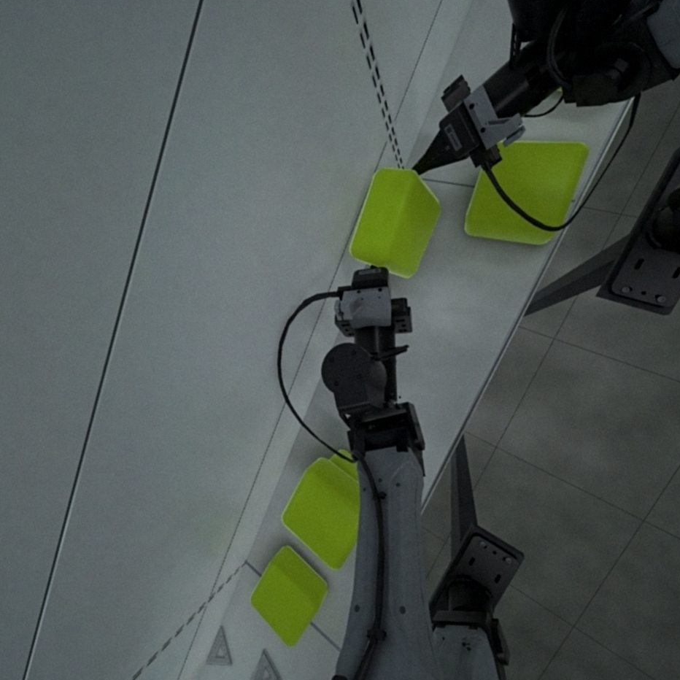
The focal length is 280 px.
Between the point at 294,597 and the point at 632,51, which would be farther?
the point at 294,597

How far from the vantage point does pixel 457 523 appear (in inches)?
24.97

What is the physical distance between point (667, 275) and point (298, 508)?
624 mm

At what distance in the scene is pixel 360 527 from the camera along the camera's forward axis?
25.0 cm

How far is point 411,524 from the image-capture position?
0.246m

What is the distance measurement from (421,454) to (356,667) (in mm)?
199

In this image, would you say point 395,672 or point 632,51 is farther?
point 632,51

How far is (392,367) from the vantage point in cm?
36.8

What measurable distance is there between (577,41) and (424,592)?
49.0 centimetres

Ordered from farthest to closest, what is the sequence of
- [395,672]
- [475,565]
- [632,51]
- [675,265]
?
[475,565] > [675,265] > [632,51] > [395,672]

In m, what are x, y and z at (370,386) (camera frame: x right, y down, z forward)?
(0.031, 0.048, 0.296)

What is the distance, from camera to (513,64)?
312mm

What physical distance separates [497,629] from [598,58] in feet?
2.055

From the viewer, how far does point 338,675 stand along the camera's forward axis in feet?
0.569

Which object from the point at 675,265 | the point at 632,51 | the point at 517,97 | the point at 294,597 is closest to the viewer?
the point at 632,51

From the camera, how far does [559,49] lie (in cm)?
29.5

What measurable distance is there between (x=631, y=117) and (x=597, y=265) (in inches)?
13.68

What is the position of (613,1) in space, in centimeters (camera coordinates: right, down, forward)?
(23.7, -29.4, 26.5)

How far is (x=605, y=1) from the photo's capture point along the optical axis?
261mm

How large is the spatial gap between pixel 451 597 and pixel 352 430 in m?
0.348

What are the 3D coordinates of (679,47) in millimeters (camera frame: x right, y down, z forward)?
(251, -217, 227)

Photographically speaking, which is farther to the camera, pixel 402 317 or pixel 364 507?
pixel 402 317

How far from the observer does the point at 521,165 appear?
42.1 centimetres
